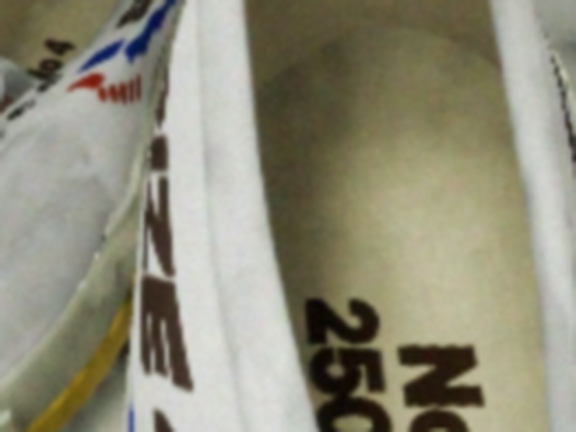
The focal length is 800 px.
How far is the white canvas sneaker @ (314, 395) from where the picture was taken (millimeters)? 120mm.
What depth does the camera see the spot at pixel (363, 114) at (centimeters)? 13.1cm.
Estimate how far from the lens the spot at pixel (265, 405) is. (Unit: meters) 0.079m.
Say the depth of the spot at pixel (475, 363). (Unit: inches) 4.7in.
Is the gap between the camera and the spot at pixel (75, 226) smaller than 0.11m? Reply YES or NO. NO.
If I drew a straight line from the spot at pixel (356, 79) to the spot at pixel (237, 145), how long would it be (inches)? 2.3in.
